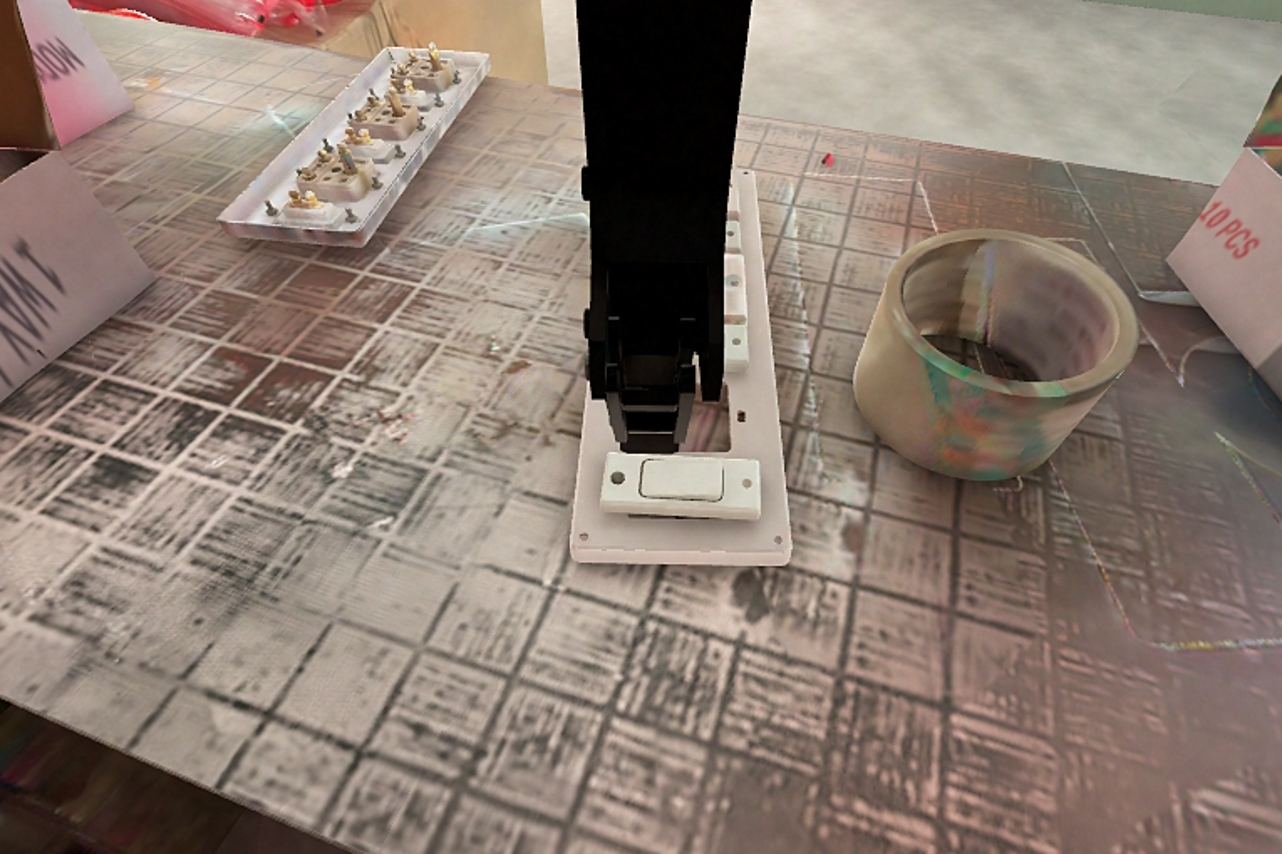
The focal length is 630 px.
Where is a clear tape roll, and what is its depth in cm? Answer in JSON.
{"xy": [994, 434], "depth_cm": 22.9}
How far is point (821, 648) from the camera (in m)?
0.21
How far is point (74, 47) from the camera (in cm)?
40.3
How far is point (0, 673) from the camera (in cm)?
20.4
